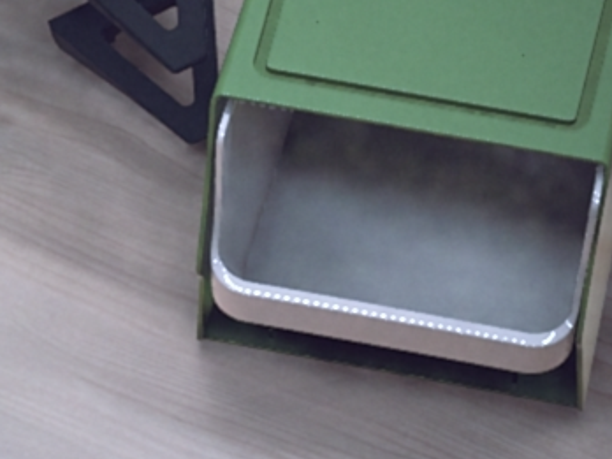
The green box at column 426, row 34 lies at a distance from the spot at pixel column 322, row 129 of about 0.13 m.
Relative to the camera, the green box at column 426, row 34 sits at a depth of 1.37 m.
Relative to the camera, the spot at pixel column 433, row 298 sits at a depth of 1.44 m.
